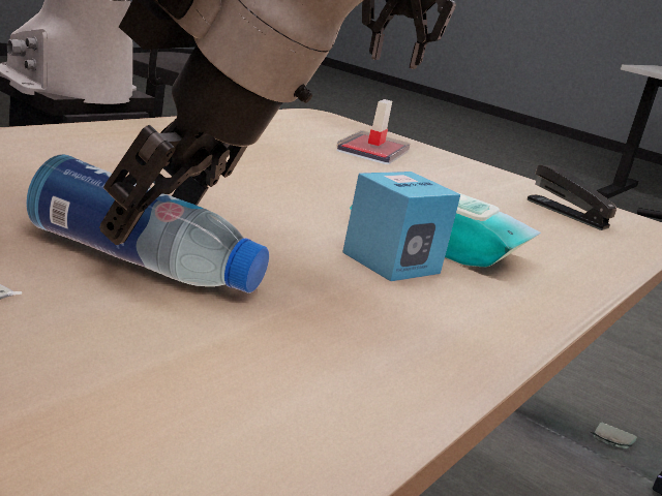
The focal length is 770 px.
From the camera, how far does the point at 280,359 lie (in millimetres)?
539

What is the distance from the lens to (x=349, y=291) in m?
0.670

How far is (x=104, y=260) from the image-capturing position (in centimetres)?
63.5

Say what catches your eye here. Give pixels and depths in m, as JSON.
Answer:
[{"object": "pale flat slab", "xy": [605, 431], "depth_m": 1.950}, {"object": "small blue box", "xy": [408, 242], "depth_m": 0.702}, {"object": "black stapler", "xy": [578, 191], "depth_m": 1.029}]

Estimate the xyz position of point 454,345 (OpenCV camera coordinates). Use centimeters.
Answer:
(9.8, 7.7, 61.1)

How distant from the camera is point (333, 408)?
493mm

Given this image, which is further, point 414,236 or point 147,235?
point 414,236

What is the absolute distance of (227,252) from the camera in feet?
1.958

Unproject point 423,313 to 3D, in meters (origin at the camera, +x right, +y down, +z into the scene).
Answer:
(0.079, 0.056, 0.658)

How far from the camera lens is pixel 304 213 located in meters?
0.847

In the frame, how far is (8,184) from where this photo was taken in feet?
2.486

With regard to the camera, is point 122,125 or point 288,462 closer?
point 288,462

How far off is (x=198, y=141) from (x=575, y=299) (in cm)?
41.0

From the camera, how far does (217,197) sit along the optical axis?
2.757 ft

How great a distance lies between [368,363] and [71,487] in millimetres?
237

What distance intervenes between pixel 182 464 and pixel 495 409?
230 millimetres

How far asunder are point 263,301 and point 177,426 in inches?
7.44

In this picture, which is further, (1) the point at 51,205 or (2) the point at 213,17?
(1) the point at 51,205
